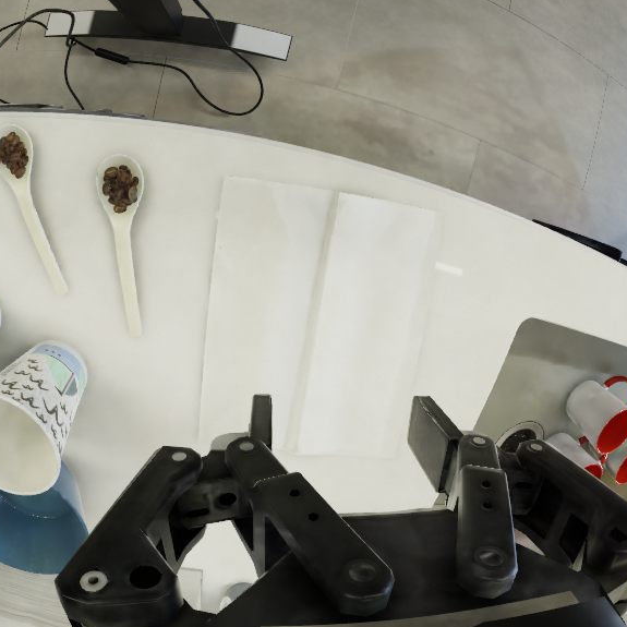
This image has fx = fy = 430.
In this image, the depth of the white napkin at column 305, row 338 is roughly 0.36 m.
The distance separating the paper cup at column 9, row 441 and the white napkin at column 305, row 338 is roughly 0.26 m.
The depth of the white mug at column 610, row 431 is 0.62 m.
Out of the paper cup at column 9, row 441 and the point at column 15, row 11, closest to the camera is the paper cup at column 9, row 441.
